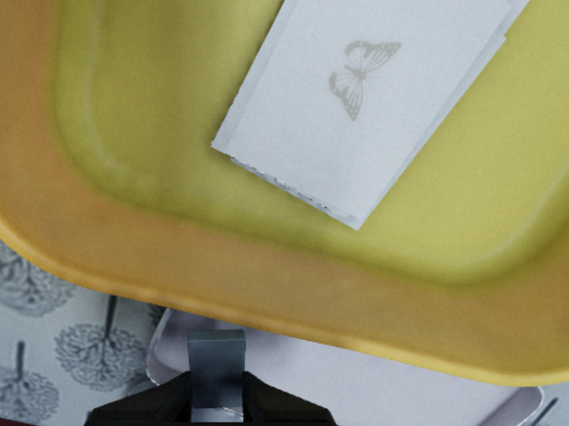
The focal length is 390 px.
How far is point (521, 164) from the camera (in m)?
0.17
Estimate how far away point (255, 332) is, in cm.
21.1
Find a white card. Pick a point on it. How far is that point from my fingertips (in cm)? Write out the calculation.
Where the fingertips would meet: at (217, 384), depth ~ 18.2 cm
White card: at (385, 27), depth ~ 13.9 cm
Ahead = object depth - fingertip depth = 13.9 - 18.2 = -4.3 cm
Right of the fingertips ~ 6.1 cm
Down from the fingertips ~ -14.3 cm
Total distance = sqrt(ahead**2 + right**2 + down**2) = sqrt((-4.3)**2 + 6.1**2 + (-14.3)**2) = 16.1 cm
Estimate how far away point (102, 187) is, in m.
0.17
